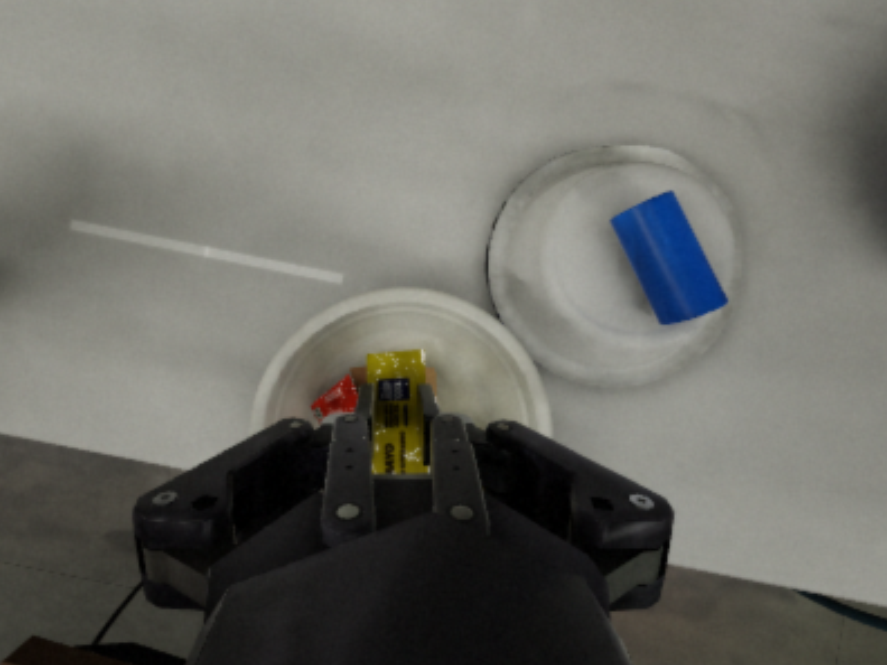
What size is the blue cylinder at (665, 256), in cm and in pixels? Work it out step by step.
Real size: about 6.0 cm
Opposite edges: (639, 203), (696, 317)
Size in pixels = sqrt((696 - 639)^2 + (317 - 203)^2) = 127 px
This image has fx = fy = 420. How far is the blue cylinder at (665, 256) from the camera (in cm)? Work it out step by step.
Distance from the camera = focal length * real size / size in pixels = 420 * 6.0 / 127 = 19.8 cm
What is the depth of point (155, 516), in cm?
9.8
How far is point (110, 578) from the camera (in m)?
1.119
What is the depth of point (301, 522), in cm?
10.1
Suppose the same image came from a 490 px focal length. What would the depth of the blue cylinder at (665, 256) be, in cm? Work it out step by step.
Distance from the camera = focal length * real size / size in pixels = 490 * 6.0 / 127 = 23.1 cm
